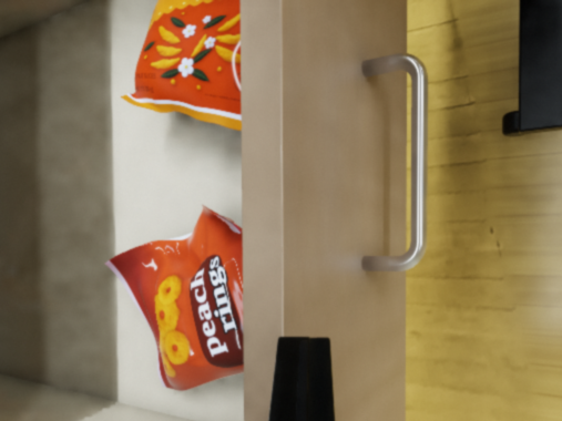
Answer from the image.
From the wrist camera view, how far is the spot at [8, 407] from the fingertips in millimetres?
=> 396
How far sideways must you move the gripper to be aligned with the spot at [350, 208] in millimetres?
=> right by 20
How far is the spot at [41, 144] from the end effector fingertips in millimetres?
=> 448
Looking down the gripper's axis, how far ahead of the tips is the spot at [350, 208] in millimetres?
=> 127
